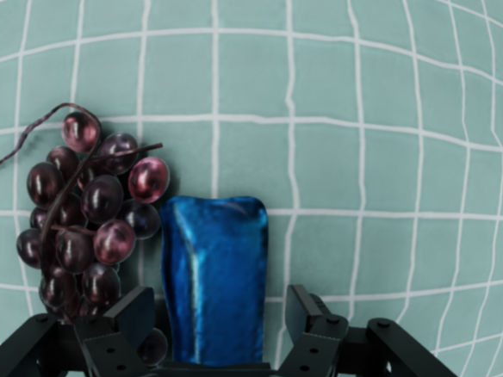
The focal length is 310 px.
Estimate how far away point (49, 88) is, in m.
0.150
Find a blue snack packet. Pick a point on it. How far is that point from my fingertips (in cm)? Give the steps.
Where the fingertips would meet: at (219, 303), depth ≈ 15.1 cm
Blue snack packet: at (205, 275), depth ≈ 14.9 cm
Forward = object depth − fingertip depth = 14.9 − 15.1 = -0.2 cm
Right of the fingertips ≈ -0.7 cm
Down from the fingertips ≈ -1.5 cm
Distance = √(forward² + right² + down²) = √((-0.2)² + (-0.7)² + (-1.5)²) = 1.7 cm
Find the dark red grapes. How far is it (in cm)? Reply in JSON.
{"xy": [60, 231], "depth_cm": 14.3}
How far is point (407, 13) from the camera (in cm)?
13.6
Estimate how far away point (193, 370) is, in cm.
8.0
